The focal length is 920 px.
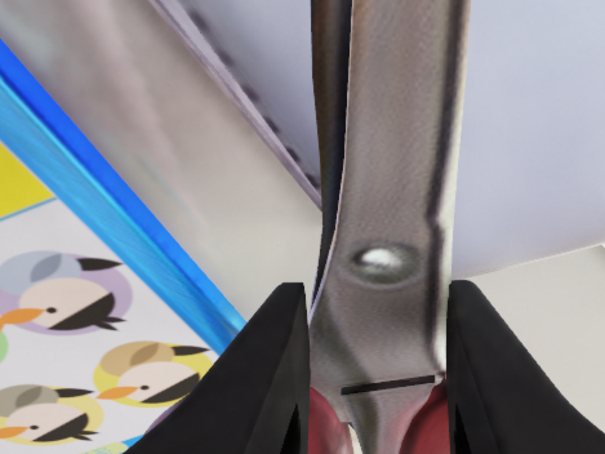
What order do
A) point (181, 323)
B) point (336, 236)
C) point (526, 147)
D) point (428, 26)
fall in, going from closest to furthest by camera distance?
point (428, 26) → point (336, 236) → point (526, 147) → point (181, 323)

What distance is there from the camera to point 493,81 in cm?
15.5

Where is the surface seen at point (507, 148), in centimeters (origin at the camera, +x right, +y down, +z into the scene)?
(3.8, -1.4, 16.8)

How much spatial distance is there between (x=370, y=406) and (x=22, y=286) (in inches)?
4.83

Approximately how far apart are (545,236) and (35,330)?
132 millimetres

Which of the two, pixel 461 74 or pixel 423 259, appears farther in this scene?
pixel 423 259

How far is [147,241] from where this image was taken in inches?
8.65

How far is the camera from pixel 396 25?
0.08m

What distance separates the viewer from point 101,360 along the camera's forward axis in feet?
0.84

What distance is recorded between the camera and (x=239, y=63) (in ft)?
0.51

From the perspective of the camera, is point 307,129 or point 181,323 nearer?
point 307,129

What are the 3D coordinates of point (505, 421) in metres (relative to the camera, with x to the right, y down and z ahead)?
(0.017, 0.016, 0.076)

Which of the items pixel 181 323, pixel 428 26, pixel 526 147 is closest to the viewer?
pixel 428 26

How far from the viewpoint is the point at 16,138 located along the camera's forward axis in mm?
191

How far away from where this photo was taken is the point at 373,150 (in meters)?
0.09

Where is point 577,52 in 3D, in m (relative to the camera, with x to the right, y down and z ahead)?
(0.046, -0.029, 0.149)

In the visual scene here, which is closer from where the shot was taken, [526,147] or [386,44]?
[386,44]

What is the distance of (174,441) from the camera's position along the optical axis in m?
0.08

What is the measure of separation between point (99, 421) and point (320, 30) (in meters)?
0.22

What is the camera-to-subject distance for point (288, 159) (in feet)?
0.59

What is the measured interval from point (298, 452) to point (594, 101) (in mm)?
87

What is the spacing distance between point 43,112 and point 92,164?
0.02 meters

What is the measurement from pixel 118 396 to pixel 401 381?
0.16 m
